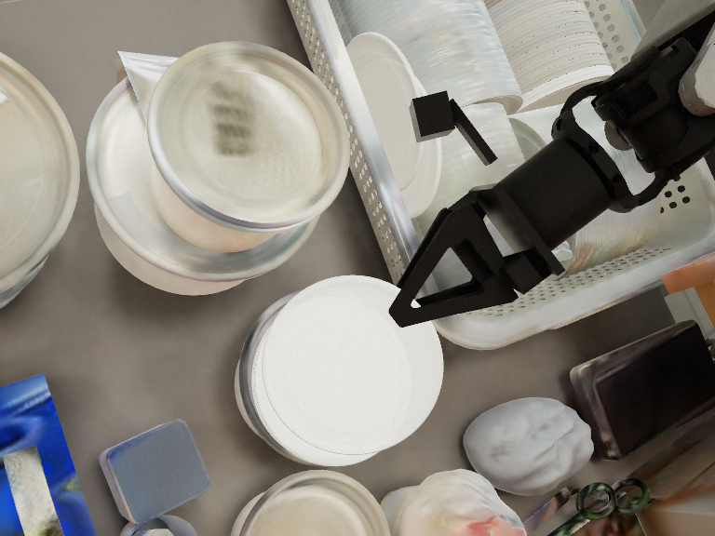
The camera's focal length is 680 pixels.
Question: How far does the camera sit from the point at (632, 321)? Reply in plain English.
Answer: In camera coordinates, the point at (632, 321) has a depth of 29.0 inches.

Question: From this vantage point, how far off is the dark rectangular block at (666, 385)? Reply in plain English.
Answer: In this image, the depth of the dark rectangular block at (666, 385) is roughly 27.0 inches.

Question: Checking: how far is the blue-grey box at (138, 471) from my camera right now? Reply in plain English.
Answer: In camera coordinates, the blue-grey box at (138, 471) has a depth of 17.1 inches.

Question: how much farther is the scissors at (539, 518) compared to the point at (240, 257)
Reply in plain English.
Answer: Subtracting the depth of the point at (240, 257) from that of the scissors at (539, 518) gives 8.1 inches.

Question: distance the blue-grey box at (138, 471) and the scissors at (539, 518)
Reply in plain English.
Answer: A string stretched from the blue-grey box at (138, 471) to the scissors at (539, 518) would measure 14.8 inches.

